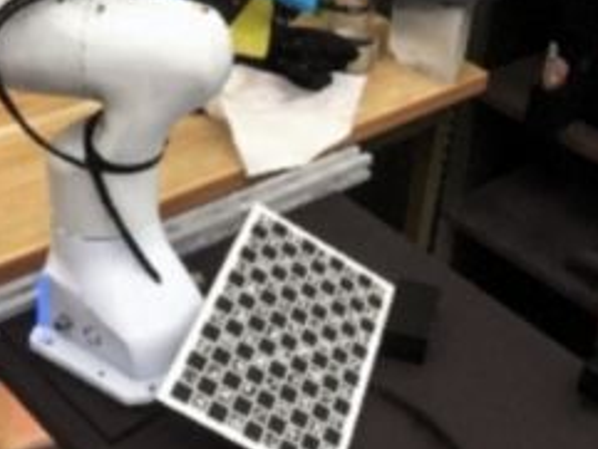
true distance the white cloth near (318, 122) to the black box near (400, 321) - 0.5 meters
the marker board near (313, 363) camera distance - 1.1 meters
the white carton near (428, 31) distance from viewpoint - 1.7 meters
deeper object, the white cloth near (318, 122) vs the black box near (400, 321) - The white cloth
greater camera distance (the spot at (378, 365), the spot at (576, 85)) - The spot at (576, 85)
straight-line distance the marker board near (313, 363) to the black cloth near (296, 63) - 0.8 meters
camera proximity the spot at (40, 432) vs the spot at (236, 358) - The spot at (236, 358)
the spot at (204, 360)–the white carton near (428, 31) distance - 0.9 meters
